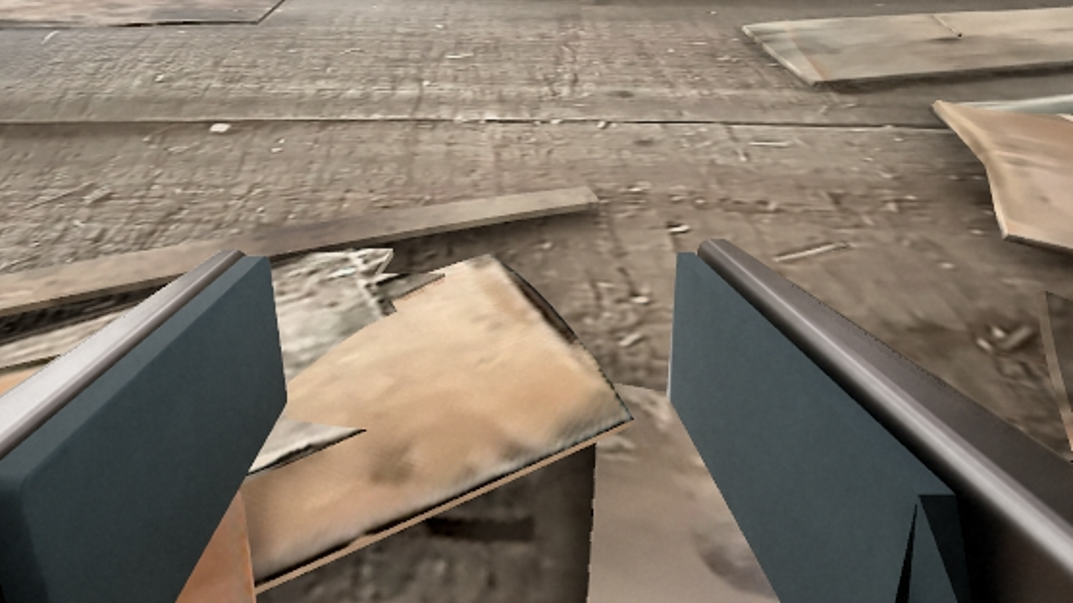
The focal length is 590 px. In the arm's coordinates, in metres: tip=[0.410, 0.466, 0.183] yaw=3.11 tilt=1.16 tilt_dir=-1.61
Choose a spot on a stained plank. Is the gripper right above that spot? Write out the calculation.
Stained plank: pixel (440, 413)
Going straight down, the gripper lands at: (477, 588)
Gap right in the picture ~ -0.008 m
Gap up in the picture ~ 0.030 m
Picture right, in the arm's axes = (cos(yaw), sin(yaw)) = (cos(3.11), sin(3.11)) = (-1.000, 0.032)
Picture up, in the arm's axes = (-sin(yaw), cos(yaw)) = (-0.032, -1.000)
Move = gap right * picture right + gap up * picture up = -0.008 * (-1.000, 0.032) + 0.030 * (-0.032, -1.000) = (0.007, -0.030) m
Goal = tip + move = (0.410, 0.466) + (0.007, -0.030) = (0.417, 0.436) m
Distance to move = sqrt(0.007**2 + (-0.030)**2) = 0.031 m
Lined up (within 0.02 m)? 0.031 >= 0.02, so no
